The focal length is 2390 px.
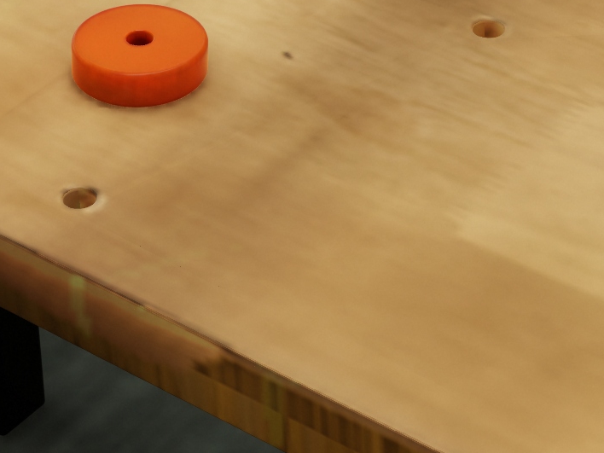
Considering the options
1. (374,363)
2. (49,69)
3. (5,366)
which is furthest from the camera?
(5,366)

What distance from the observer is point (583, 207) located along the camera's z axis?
60.0 cm

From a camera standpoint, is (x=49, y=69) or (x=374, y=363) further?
(x=49, y=69)

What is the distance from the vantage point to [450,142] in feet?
2.042

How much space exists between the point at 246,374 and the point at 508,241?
0.253 feet

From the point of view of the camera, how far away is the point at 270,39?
26.03 inches

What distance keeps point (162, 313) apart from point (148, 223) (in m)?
0.036

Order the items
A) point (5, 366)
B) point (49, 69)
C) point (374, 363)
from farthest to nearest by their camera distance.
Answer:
point (5, 366) > point (49, 69) > point (374, 363)

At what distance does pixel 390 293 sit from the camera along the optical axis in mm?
573

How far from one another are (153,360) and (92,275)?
0.083ft

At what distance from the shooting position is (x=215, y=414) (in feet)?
1.883

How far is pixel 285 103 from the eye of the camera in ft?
2.088

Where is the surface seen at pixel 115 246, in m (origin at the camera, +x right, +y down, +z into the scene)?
(-0.046, 0.005, 0.588)

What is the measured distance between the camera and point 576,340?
1.835 ft

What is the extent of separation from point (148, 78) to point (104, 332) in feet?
0.260

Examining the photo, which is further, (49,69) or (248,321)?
(49,69)

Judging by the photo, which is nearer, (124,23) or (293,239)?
(293,239)

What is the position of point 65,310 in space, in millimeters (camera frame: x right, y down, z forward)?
(-58, 21, 591)

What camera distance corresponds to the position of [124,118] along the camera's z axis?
631mm

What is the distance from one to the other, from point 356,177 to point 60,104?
85 mm

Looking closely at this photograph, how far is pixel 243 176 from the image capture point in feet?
2.003

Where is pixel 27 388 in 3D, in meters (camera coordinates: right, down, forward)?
(-0.184, 0.109, 1.606)

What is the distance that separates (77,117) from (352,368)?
0.405 ft
